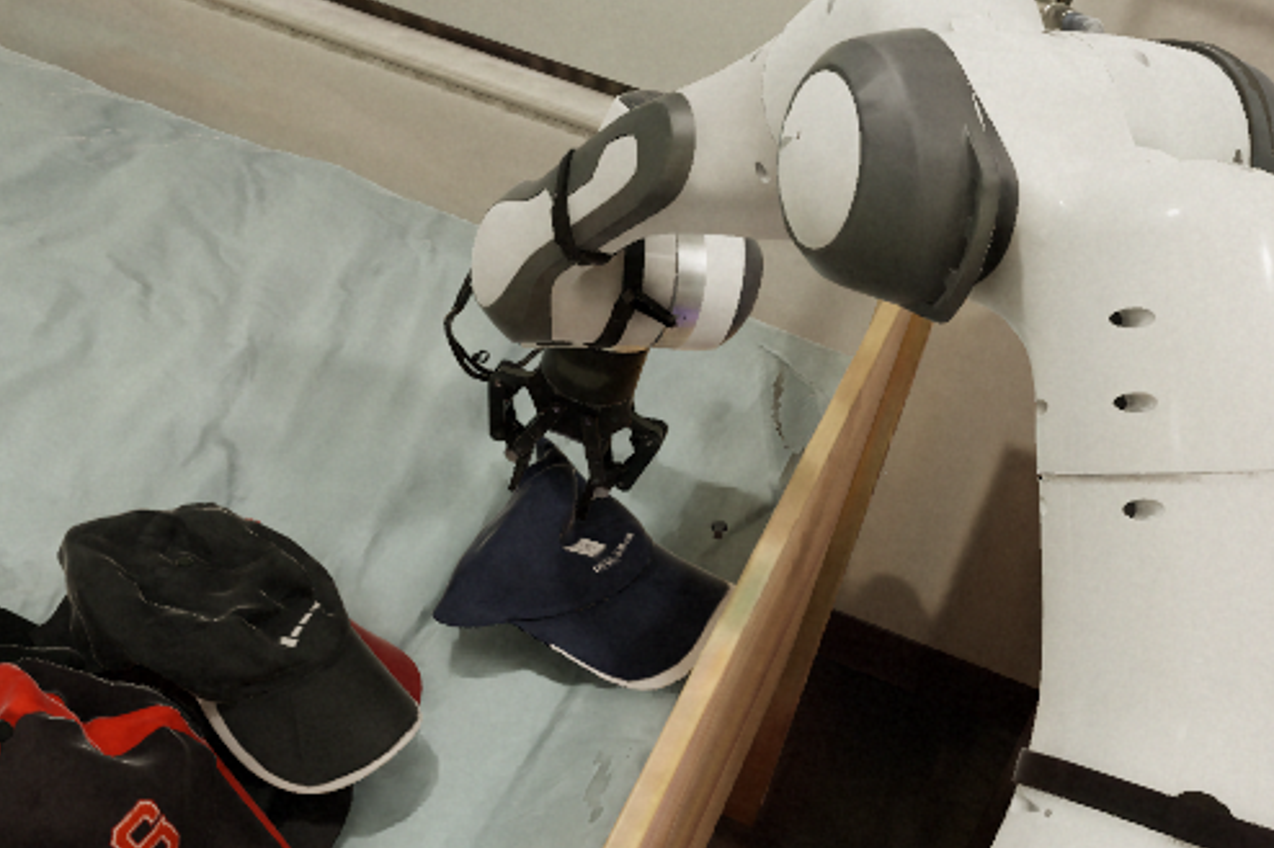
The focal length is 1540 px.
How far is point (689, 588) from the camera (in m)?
1.163
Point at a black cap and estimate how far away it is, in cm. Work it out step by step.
Position in the image: (235, 632)
Endpoints: (64, 534), (412, 738)
Size in pixels = sqrt((412 - 64)^2 + (738 - 534)^2) = 403 px
Actual size: about 27.7 cm
Depth = focal length * actual size / size in pixels = 1540 * 27.7 / 403 = 105.9 cm
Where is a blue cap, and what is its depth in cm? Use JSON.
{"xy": [607, 601], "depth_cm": 114.8}
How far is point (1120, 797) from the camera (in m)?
0.494
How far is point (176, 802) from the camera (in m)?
0.903
